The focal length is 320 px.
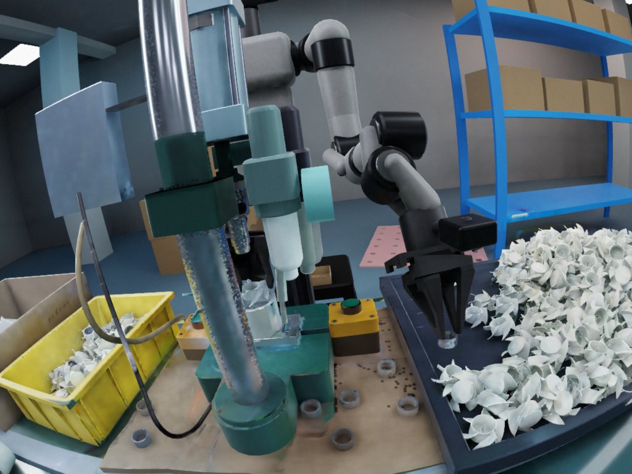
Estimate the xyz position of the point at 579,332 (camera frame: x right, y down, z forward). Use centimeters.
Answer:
(30.6, 11.1, 27.6)

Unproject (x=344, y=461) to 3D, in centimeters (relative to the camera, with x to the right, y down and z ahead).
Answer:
(2.8, 22.1, 26.4)

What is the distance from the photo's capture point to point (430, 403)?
0.950ft

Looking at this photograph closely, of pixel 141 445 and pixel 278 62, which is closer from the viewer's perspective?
pixel 141 445

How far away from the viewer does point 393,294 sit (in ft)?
1.747

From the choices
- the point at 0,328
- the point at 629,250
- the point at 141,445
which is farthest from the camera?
the point at 0,328

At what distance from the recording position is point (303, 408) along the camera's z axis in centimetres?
34.0

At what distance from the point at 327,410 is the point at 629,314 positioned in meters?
0.399

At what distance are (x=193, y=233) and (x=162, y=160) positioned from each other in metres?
0.060

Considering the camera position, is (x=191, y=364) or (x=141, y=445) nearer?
(x=141, y=445)

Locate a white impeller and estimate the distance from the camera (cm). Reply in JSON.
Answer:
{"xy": [250, 288], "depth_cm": 40.0}

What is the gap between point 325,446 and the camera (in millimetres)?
286

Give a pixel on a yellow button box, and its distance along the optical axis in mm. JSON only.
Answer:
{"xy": [350, 321], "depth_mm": 420}

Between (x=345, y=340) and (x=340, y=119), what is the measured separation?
0.432 meters

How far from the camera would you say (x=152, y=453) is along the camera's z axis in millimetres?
276

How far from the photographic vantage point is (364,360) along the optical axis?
1.375ft

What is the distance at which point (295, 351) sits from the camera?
0.378 meters

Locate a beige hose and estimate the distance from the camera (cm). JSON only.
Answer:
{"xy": [78, 264], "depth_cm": 27.6}

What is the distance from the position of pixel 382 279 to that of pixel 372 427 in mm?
326

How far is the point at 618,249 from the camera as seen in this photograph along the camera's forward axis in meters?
0.333

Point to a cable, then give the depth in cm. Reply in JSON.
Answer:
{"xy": [130, 359], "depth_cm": 25.5}
